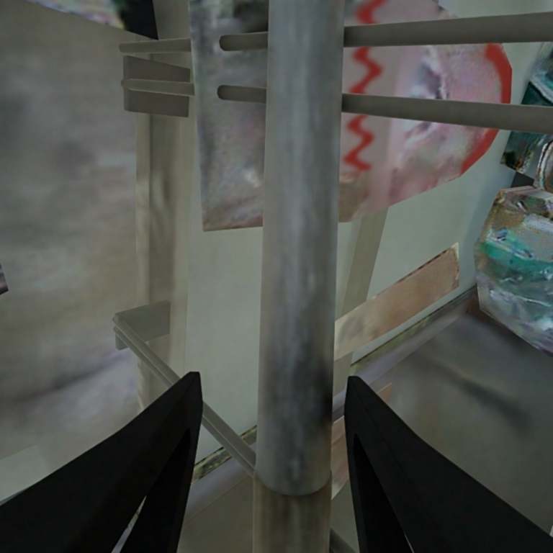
1. How far is the point at (x=56, y=5) from the long-handled utensil at (x=289, y=151)?
85 millimeters
2. Quick one: how much further out is the tan tag at (x=358, y=330) than the long-handled utensil at (x=289, y=151)?
125 millimeters
3. Compute the depth of the point at (x=387, y=523) in camera coordinates.
86 millimeters
4. Tell me how far it is between the point at (x=512, y=140) and the tan tag at (x=358, y=330).
725 millimeters
5. Is the point at (x=496, y=73) set back farther from the camera than the point at (x=512, y=140)? Answer yes or no.
no
6. what depth is the point at (x=505, y=281) at
715 millimeters
7. What is the depth separation between the point at (x=56, y=5) and the point at (x=389, y=397), the farther of the two?
101 millimeters
